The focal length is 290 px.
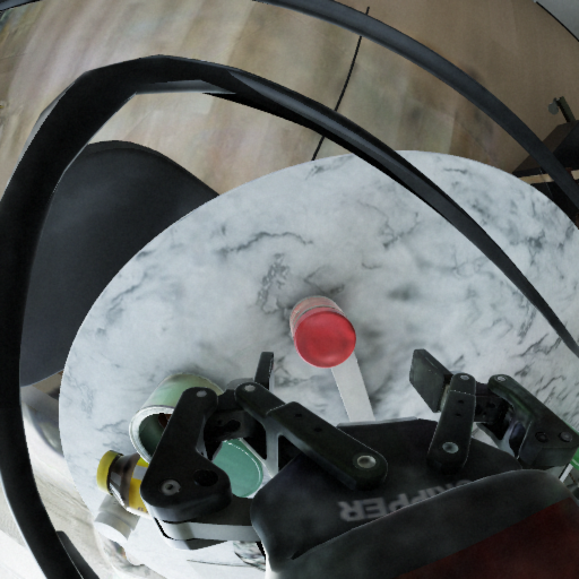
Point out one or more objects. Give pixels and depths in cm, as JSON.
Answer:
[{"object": "red lid jar", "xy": [301, 305], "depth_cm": 22.6}]

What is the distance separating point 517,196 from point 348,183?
195 mm

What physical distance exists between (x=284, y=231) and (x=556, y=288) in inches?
13.59

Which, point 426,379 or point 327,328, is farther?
point 327,328

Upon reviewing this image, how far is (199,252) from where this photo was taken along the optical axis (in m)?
0.235

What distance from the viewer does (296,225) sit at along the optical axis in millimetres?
232

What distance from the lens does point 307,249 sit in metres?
0.236

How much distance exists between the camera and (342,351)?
7.82 inches

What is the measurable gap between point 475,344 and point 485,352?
0.022 m

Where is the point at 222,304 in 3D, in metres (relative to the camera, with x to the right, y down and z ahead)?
(-0.058, 0.013, 0.244)

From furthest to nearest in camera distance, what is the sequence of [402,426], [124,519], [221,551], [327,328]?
1. [221,551]
2. [124,519]
3. [327,328]
4. [402,426]

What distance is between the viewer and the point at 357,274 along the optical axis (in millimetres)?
241

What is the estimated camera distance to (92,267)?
32.0 cm

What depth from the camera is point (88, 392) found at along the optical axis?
26.2cm

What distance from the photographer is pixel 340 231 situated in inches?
9.21

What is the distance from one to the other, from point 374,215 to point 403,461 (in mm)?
203

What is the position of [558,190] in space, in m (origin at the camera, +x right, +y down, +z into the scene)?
(0.962, -0.354, 0.661)

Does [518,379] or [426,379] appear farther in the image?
[518,379]
